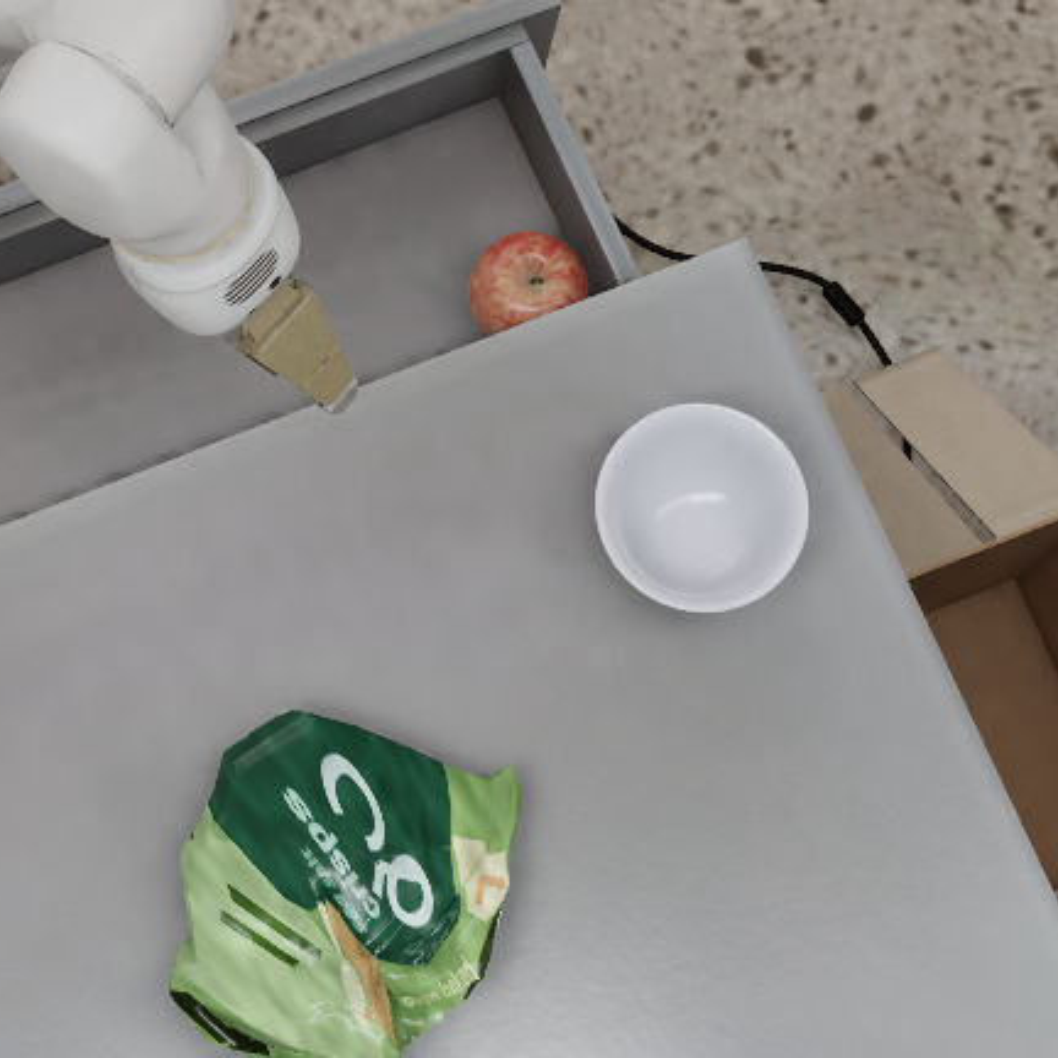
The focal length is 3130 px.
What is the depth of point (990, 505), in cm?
241.6
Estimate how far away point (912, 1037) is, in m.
1.79
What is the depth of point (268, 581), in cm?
181.2
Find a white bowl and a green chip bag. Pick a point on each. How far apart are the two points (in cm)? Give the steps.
White bowl: pixel (731, 530), depth ~ 183.5 cm
Green chip bag: pixel (334, 939), depth ~ 170.4 cm
Offset in the image plane ~ 31.6 cm
Depth offset = 183.5 - 170.4 = 13.1 cm
Straight-line distance = sqrt(offset in the image plane**2 + depth offset**2) = sqrt(31.6**2 + 13.1**2) = 34.2 cm
